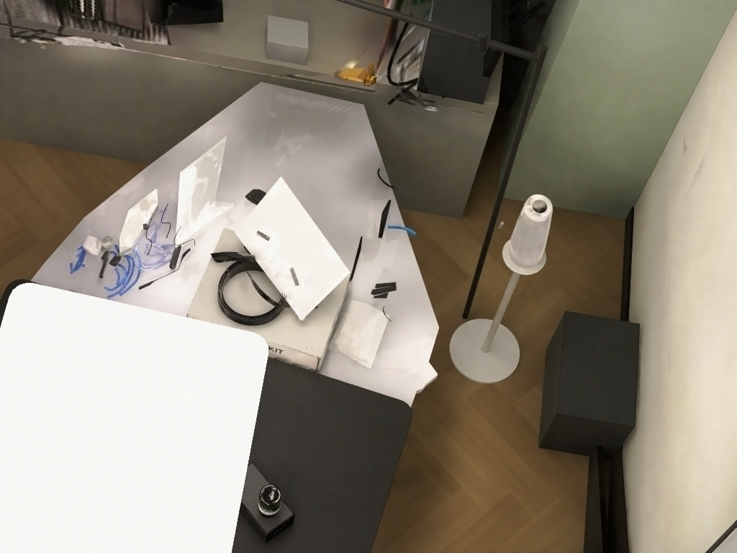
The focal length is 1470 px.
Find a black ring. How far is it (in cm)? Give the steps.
Pixel: (238, 266)
Edge pixels: (214, 252), (268, 322)
Size in pixels = sqrt((268 - 214)^2 + (322 - 252)^2) = 88 px
Actual size: about 27.9 cm
Depth = focal length * actual size / size in pixels = 1470 * 27.9 / 88 = 466.1 cm
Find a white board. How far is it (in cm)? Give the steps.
Pixel: (312, 261)
Edge pixels: (257, 204), (326, 295)
Size in pixels = sqrt((326 - 257)^2 + (295 - 204)^2) = 114 px
Actual size: about 34.5 cm
Depth = focal length * actual size / size in pixels = 1470 * 34.5 / 114 = 444.9 cm
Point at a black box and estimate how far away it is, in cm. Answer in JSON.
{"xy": [289, 522], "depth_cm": 419.1}
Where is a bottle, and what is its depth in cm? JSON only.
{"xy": [271, 507], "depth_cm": 405.7}
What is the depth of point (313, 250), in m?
4.388
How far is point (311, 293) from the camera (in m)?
4.403
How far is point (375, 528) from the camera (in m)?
4.253
